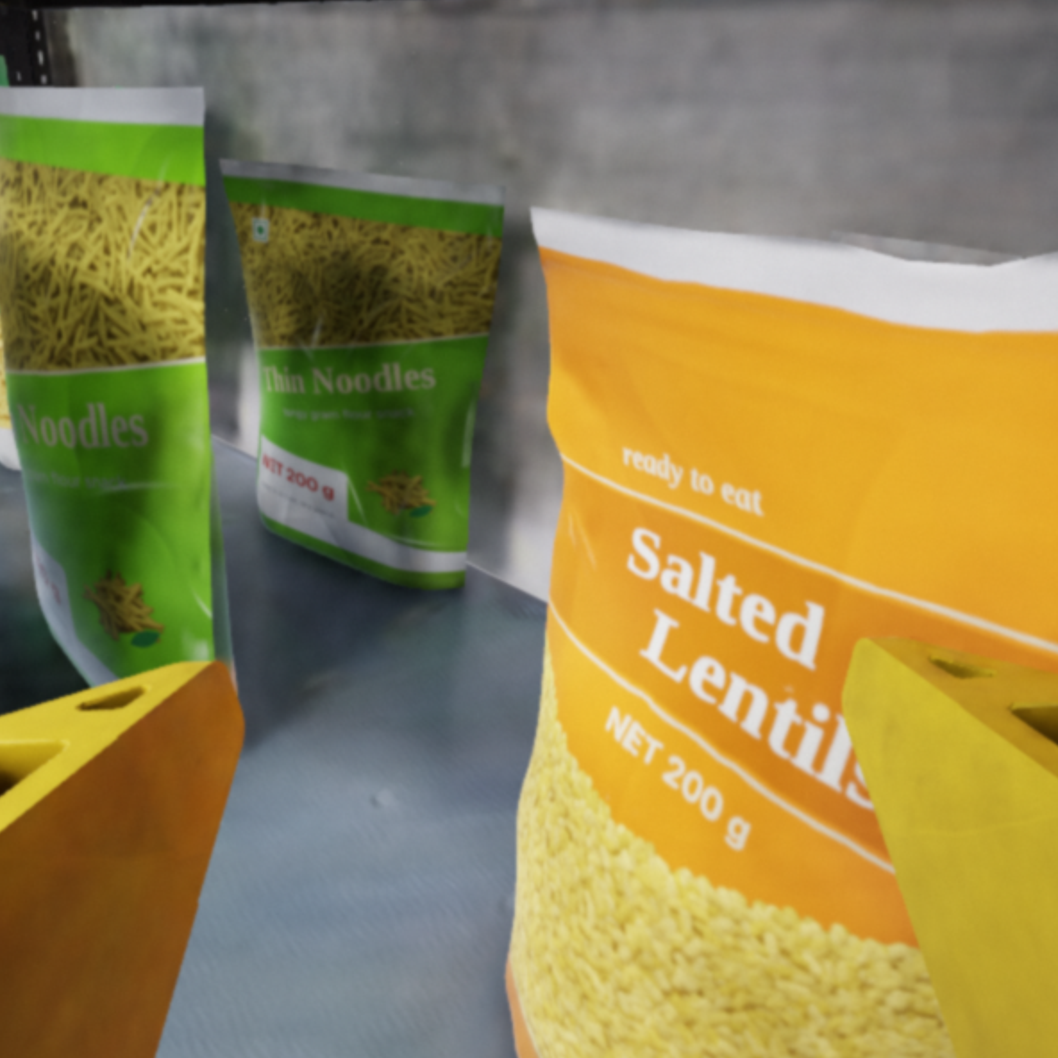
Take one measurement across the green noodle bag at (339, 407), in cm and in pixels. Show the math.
True size ≈ 25.0 cm
Edge pixels: (324, 555), (364, 173)
Apparent size = √((364 - 324)² + (555 - 173)²) = 384 px
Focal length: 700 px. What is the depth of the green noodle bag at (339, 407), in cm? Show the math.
Distance from the camera = focal length × true size / apparent size = 700 × 25.0 / 384 = 45.6 cm
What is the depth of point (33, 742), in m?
0.070
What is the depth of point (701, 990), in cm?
16.2
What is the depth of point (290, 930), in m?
0.255
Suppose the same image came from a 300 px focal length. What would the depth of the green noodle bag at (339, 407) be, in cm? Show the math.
Distance from the camera = focal length × true size / apparent size = 300 × 25.0 / 384 = 19.5 cm
